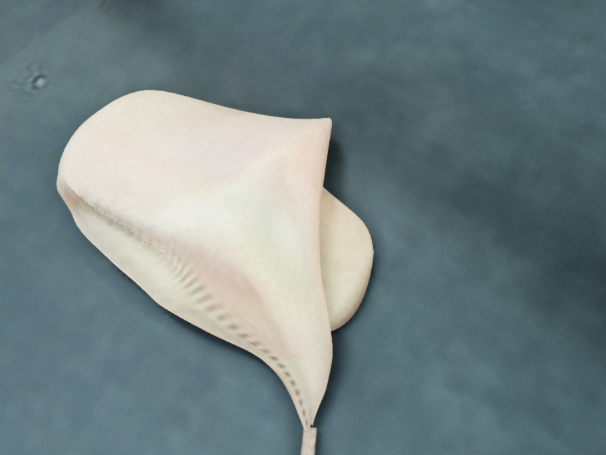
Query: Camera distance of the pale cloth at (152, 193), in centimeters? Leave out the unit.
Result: 21.5
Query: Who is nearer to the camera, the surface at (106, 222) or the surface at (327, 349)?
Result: surface at (327, 349)
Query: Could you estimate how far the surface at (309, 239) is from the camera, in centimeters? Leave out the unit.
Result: 20.8
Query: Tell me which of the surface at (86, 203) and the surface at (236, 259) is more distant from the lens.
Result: surface at (86, 203)
